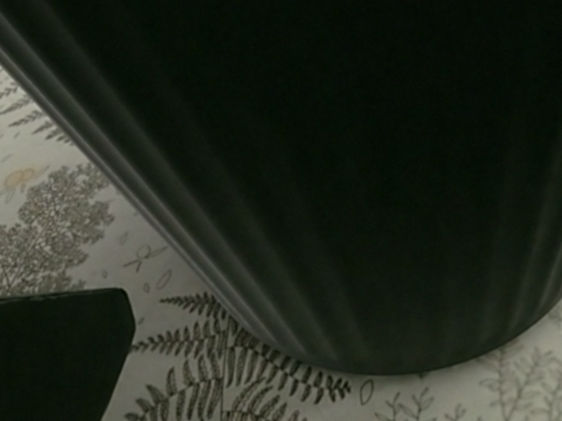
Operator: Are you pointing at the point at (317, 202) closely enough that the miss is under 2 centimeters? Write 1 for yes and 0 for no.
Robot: 1
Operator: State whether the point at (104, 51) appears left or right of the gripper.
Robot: I'm going with left.
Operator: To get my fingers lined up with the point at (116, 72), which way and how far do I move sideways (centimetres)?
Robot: About 3.9 centimeters left, I think.
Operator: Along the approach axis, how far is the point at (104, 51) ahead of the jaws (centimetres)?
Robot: Close to 0.6 centimeters.
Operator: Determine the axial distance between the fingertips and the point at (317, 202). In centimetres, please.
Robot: 1.5 centimeters forward.
